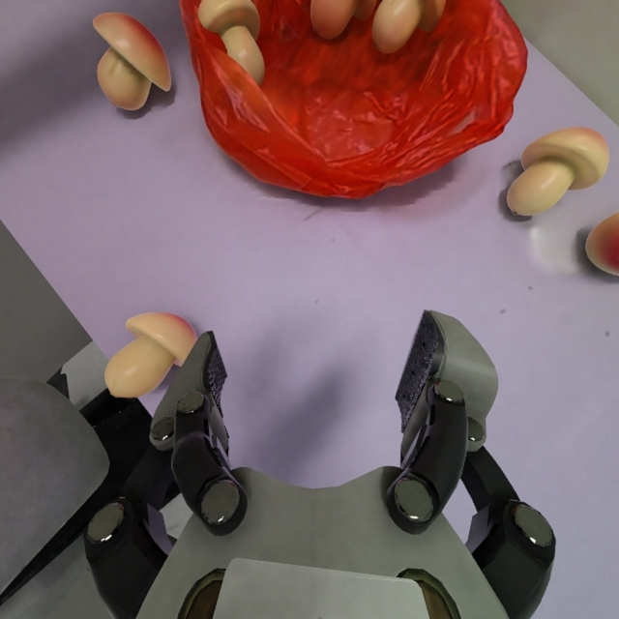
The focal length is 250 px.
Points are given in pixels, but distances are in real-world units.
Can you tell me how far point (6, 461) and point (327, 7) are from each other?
1.572 feet

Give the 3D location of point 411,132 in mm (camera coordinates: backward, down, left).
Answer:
(-240, -170, -98)

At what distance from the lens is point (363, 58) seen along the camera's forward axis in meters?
0.28

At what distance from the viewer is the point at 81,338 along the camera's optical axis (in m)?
1.01

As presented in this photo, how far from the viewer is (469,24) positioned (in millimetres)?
230

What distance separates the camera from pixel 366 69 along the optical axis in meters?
0.28

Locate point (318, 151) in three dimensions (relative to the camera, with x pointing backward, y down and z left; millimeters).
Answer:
(-268, -170, -10)

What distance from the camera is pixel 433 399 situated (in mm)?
74

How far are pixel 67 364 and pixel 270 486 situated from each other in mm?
880

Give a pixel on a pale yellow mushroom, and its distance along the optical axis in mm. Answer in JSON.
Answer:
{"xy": [165, 333], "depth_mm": 202}

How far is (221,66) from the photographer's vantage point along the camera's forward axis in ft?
0.70

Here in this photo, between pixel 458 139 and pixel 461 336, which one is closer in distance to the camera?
pixel 461 336

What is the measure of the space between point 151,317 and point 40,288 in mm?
1288

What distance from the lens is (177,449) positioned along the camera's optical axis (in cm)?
6.3

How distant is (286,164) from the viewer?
23.8cm

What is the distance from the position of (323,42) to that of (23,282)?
4.708ft

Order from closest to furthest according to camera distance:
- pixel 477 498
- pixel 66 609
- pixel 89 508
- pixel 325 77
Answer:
pixel 477 498, pixel 325 77, pixel 89 508, pixel 66 609

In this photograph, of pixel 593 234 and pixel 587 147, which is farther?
pixel 593 234
